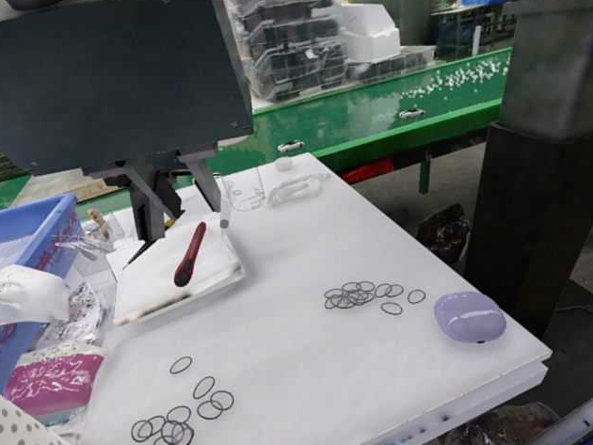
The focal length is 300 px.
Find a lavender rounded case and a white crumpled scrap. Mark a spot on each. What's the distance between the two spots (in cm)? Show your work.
Lavender rounded case: at (470, 315), depth ≈ 25.6 cm
White crumpled scrap: at (19, 289), depth ≈ 33.7 cm
Offset in the image plane ≈ 45.9 cm
Depth offset = 33.7 - 25.6 = 8.1 cm
Straight-line distance = √(offset in the image plane² + depth offset²) = √(45.9² + 8.1²) = 46.6 cm
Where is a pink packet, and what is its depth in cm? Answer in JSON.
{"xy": [54, 390], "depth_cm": 27.9}
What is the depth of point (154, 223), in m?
0.383
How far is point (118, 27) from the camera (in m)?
0.137
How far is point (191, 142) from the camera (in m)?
0.195
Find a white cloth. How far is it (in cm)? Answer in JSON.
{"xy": [302, 185], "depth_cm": 53.5}
